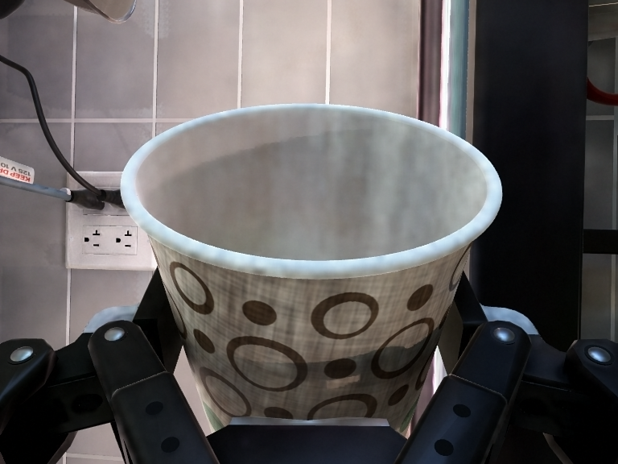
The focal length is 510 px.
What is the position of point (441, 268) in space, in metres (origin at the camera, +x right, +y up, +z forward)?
(0.026, -0.007, 0.102)

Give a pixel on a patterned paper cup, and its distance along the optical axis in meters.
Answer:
(278, 244), 0.178 meters

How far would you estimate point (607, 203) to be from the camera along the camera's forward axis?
54.5 cm

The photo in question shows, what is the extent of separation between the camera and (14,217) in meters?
0.63

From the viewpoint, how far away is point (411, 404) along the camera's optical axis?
137 mm

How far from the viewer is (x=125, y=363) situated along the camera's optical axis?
0.11 meters

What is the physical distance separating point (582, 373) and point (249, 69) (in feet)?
1.80

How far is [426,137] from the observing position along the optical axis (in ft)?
0.48

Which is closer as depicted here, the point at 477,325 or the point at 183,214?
the point at 477,325

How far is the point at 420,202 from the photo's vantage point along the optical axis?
0.15 m

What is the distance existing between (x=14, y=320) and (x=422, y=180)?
627 millimetres

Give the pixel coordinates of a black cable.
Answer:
(34, 89)

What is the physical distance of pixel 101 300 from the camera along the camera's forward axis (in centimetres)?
61.2

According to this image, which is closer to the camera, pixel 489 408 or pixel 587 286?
pixel 489 408

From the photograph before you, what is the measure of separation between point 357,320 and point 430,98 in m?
0.49

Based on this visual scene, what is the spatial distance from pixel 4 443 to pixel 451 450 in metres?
0.09

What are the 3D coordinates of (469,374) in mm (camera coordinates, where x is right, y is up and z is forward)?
(33, -29, 104)

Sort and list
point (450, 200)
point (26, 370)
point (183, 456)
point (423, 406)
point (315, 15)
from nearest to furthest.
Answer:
point (183, 456), point (26, 370), point (450, 200), point (423, 406), point (315, 15)

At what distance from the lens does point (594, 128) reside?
0.55 meters
